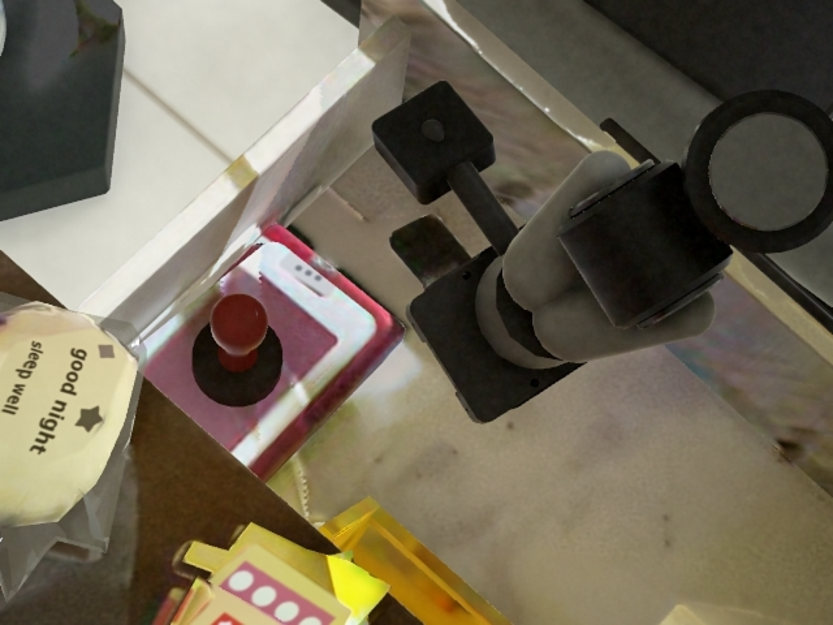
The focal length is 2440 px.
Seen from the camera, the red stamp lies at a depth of 1168 millimetres.
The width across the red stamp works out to 43 millimetres.
